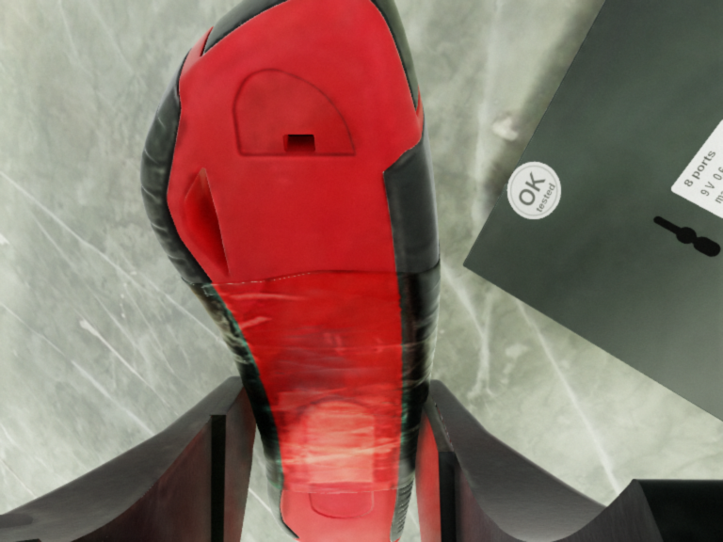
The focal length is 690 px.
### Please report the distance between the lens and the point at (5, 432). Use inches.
20.1

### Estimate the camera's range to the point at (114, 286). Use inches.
14.5

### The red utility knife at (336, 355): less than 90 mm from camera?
No.

